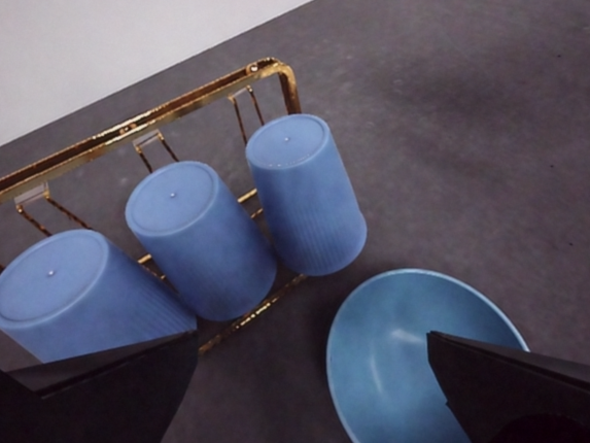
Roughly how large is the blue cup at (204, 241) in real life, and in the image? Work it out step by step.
True size ≈ 12.6 cm
Endpoints: (152, 173), (254, 307)
Size in pixels = √((254 - 152)² + (307 - 173)²) = 168 px
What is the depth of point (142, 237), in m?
0.17
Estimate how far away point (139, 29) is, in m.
0.57
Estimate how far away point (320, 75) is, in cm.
51.9
